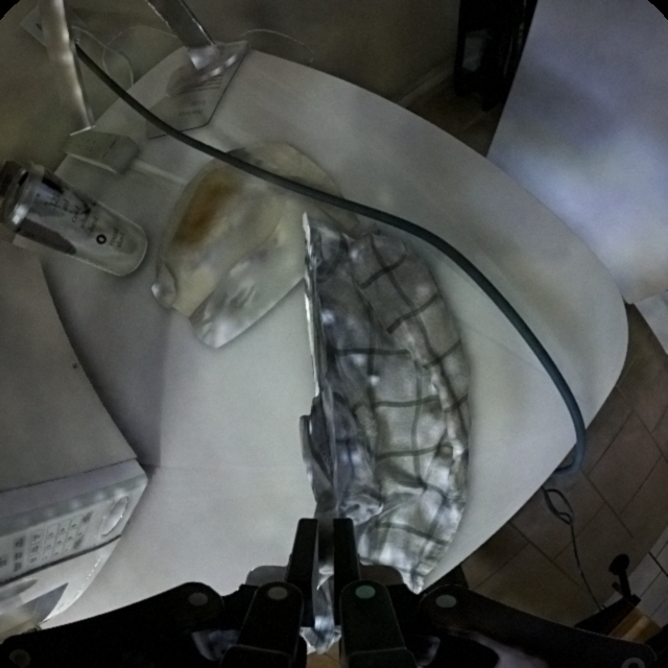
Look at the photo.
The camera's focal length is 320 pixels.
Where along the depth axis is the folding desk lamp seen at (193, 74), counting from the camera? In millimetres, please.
I'd estimate 306 millimetres.
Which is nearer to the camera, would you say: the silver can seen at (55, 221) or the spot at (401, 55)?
The silver can seen at (55, 221) is closer to the camera.
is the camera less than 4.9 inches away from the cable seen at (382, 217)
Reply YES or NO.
NO
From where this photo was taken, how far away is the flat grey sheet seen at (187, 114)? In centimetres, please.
30.2 centimetres from the camera.
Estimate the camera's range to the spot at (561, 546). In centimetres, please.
76.2 centimetres from the camera.
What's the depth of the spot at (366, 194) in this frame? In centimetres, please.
Estimated at 24.8 centimetres.
